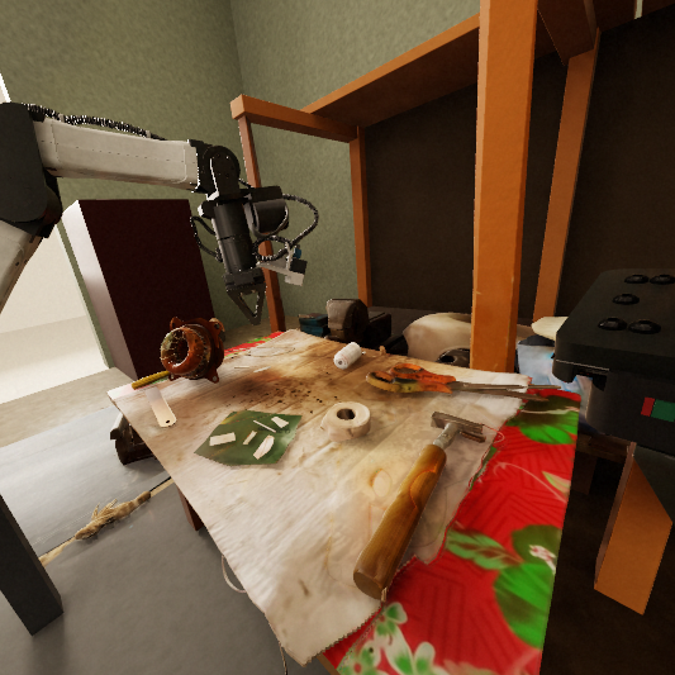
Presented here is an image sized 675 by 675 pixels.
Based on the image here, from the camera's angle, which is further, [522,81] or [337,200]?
[337,200]

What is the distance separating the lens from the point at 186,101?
5.682 ft

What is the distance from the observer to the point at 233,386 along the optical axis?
20.23 inches

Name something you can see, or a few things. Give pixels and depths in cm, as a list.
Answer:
- hammer [417,493]: 25.3 cm
- brown motor stator [198,355]: 49.7 cm
- white tape roll [346,427]: 35.3 cm
- green sandpaper sheet [229,454]: 34.1 cm

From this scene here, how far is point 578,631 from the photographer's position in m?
0.445

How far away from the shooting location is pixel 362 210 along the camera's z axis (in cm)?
128.6

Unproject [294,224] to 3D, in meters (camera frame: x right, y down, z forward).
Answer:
(-0.320, -0.770, 2.073)

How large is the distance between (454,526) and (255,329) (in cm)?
197.3

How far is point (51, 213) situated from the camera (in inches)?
14.14

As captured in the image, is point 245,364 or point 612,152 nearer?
point 245,364

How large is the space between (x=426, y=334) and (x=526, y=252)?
53.1 cm

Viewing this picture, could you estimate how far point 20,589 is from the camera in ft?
1.342

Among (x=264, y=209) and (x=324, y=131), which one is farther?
(x=324, y=131)

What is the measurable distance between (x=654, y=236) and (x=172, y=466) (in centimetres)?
118.6

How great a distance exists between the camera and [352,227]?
1794mm

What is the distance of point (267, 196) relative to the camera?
0.509m

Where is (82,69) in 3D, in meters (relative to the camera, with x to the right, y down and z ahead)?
(-1.219, -1.269, 1.355)

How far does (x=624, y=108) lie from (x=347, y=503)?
1.123 meters
